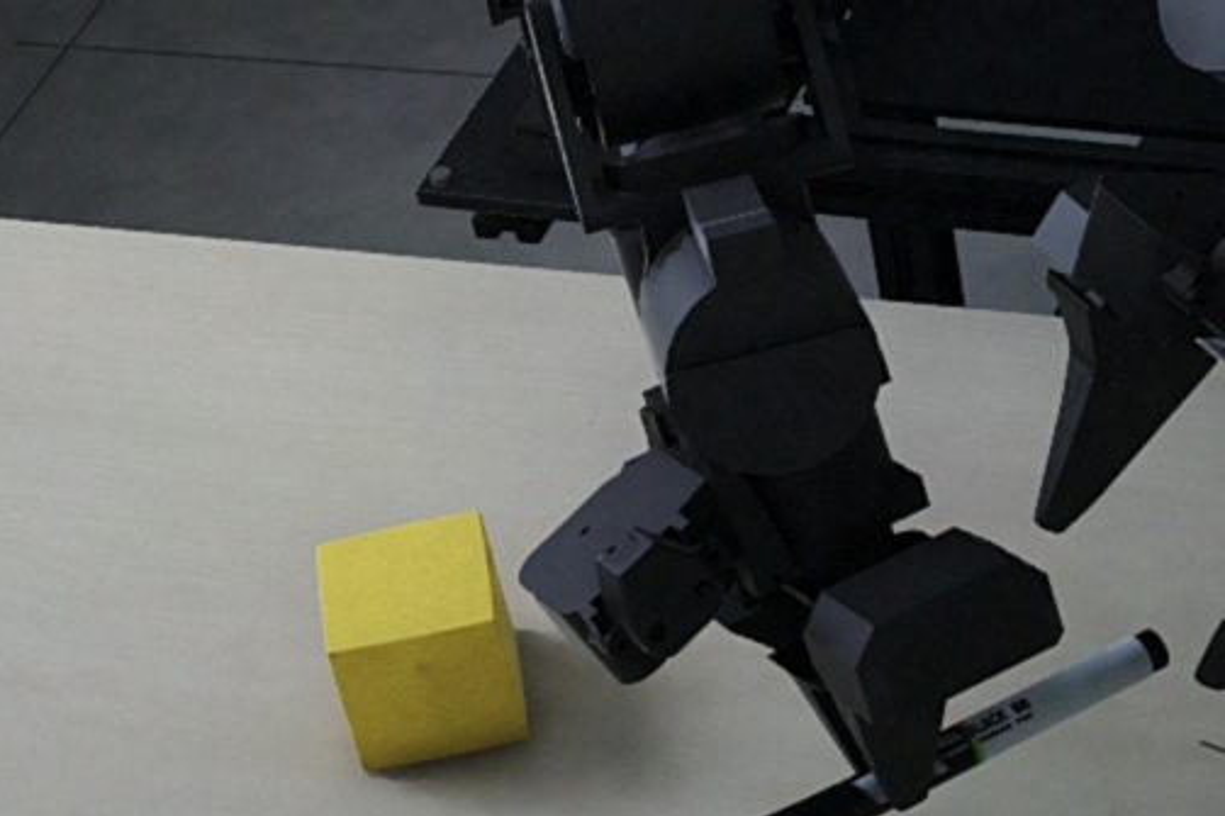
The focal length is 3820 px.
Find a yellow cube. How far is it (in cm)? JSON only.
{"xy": [410, 651], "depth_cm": 131.9}
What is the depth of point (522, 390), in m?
1.500
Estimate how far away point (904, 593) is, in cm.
105.0
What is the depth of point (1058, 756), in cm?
129.2
